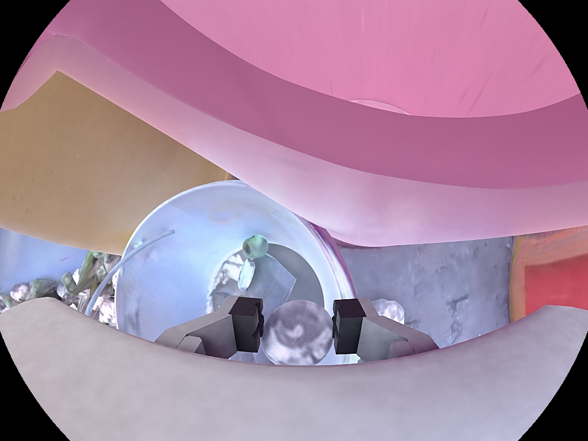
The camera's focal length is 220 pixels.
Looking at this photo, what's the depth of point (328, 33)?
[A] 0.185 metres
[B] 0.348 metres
[A] 0.185 metres
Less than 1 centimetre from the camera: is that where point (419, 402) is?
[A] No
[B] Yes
[A] No
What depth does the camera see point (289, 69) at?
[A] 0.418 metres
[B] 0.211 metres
[B] 0.211 metres
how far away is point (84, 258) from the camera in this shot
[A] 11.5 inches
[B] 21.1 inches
[A] 11.5 inches
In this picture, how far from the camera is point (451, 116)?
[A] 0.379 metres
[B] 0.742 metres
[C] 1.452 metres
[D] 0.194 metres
[D] 0.194 metres
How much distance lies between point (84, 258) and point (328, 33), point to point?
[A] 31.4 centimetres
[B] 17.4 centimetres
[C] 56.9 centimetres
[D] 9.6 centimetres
[C] 56.9 centimetres
